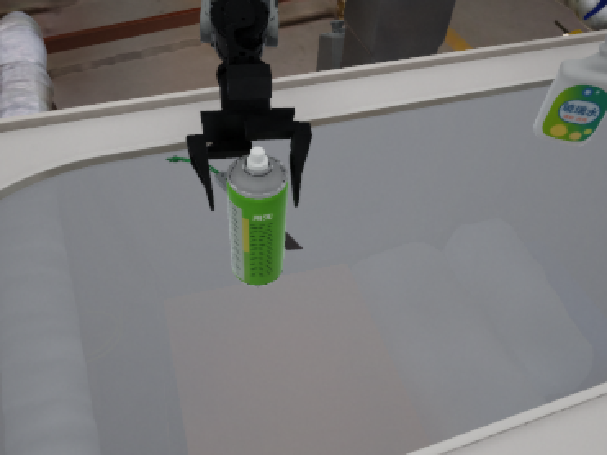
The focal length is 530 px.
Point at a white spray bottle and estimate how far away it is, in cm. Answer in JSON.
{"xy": [566, 121], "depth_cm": 82.8}
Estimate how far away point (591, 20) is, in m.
1.230
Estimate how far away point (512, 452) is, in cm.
53.8
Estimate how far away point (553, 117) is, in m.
0.828
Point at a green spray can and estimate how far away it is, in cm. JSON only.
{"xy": [262, 207], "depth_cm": 53.9}
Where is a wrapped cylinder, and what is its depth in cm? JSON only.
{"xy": [22, 64], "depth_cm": 91.7}
